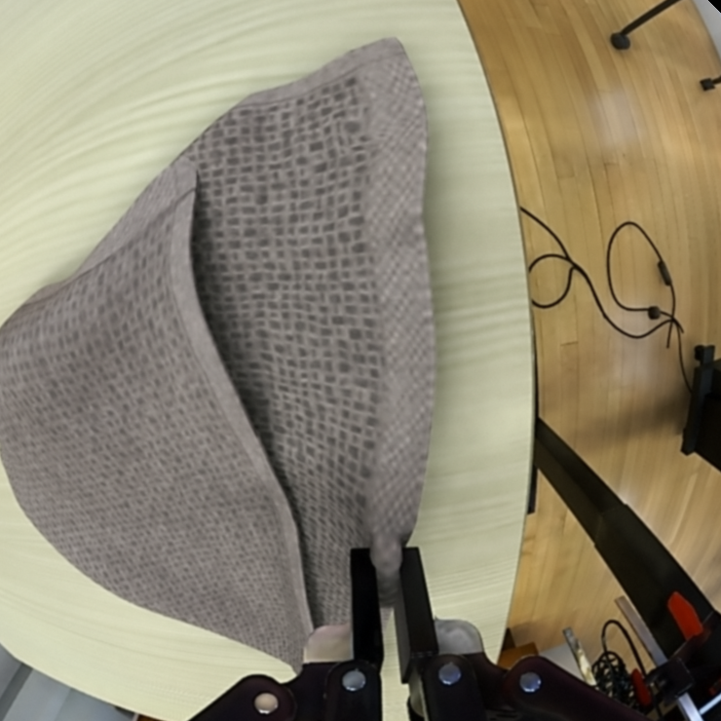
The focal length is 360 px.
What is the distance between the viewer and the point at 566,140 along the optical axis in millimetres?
711

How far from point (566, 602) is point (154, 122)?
1.900m

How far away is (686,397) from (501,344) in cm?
137.6

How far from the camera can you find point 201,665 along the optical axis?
20.2cm

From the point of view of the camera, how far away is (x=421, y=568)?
0.088 m

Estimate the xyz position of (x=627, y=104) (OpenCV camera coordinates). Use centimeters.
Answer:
(79.5, -75.6, 66.3)

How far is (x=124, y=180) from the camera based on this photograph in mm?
107

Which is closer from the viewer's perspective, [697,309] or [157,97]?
[157,97]

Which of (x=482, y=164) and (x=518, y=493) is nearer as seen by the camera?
(x=482, y=164)

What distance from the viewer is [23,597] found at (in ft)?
0.650

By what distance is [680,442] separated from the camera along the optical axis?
0.969 m

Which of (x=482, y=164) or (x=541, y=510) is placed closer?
(x=482, y=164)

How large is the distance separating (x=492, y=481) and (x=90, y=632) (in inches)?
15.01

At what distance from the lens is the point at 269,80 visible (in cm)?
9.9

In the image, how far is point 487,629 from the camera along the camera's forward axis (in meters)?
0.182

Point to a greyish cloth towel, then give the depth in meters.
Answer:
(281,400), 0.122 meters

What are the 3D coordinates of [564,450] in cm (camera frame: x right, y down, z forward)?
(42.9, 18.3, 65.5)

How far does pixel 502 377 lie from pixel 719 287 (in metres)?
1.426
